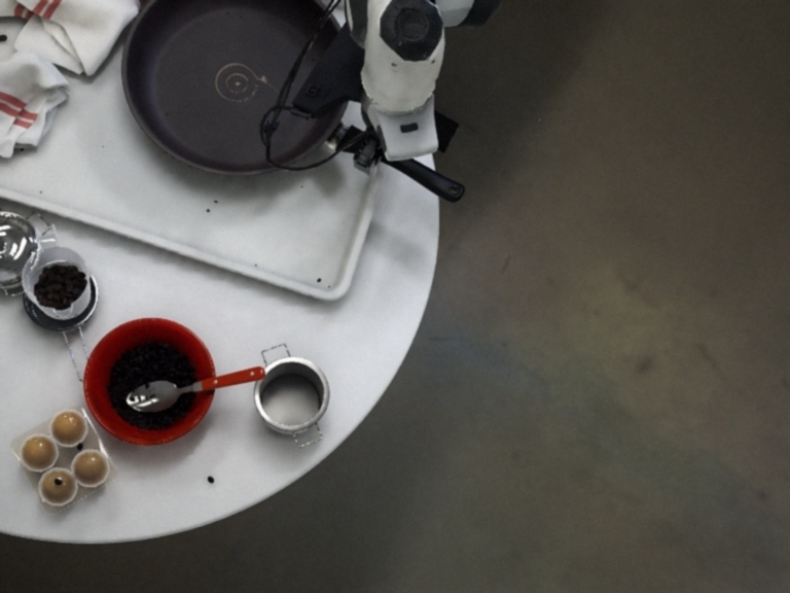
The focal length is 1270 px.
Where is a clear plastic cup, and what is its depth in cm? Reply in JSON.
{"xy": [44, 257], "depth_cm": 162.6}
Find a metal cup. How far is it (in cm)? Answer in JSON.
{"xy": [297, 399], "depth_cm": 167.1}
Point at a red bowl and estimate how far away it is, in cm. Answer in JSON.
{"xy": [112, 339], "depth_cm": 161.7}
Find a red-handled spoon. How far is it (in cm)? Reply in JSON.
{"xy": [167, 388], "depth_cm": 163.0}
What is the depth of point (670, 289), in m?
2.56
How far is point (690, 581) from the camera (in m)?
2.40
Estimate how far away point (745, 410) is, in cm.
250.3
